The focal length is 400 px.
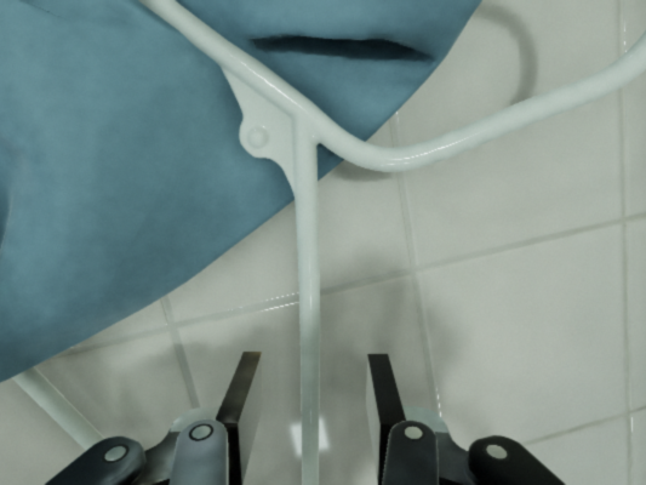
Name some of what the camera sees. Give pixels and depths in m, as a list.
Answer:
- white hanger [287, 135]: 0.116 m

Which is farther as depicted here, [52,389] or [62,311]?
[52,389]

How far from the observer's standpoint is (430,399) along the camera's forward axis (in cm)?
20.2

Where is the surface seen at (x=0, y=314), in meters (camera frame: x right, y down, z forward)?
(-0.084, 0.019, 0.105)

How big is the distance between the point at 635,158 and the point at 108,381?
26.7 cm

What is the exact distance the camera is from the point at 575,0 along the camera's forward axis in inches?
6.84

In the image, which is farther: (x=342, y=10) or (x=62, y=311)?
(x=62, y=311)

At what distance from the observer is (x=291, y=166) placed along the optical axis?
0.12 m

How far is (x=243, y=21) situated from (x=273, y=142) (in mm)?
32

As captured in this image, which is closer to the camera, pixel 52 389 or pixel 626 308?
pixel 52 389

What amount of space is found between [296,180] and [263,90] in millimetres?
26

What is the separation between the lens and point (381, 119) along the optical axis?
0.12 metres

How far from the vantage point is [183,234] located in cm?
12.3

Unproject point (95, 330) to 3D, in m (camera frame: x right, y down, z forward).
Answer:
(-0.076, 0.029, 0.134)

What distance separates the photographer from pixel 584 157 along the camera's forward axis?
0.19 metres

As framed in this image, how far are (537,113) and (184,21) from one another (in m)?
0.10

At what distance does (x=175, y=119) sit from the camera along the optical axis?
0.11 m

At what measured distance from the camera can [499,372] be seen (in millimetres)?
205
